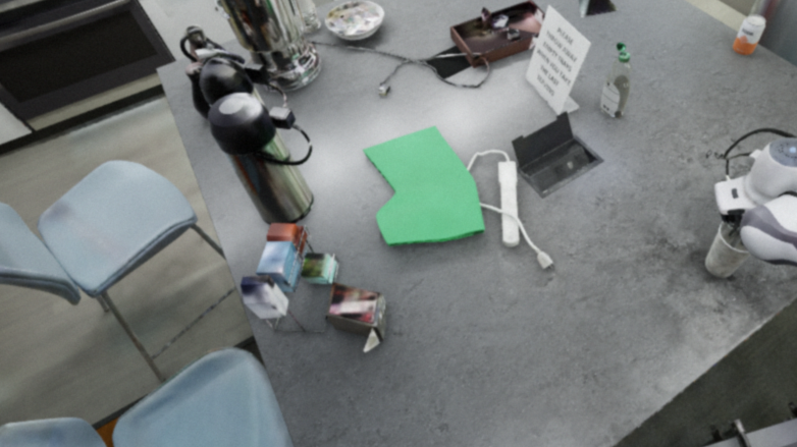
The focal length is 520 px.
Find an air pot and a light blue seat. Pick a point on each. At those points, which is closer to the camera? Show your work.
Air pot: pixel (264, 163), depth ≈ 120.5 cm
Light blue seat: pixel (137, 223), depth ≈ 186.3 cm
Depths: 120.5 < 186.3
Answer: air pot
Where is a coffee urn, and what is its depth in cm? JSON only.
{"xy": [280, 18], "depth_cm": 154.7}
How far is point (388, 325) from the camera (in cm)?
120.6
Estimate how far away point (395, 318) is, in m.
1.216
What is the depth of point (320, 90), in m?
1.721
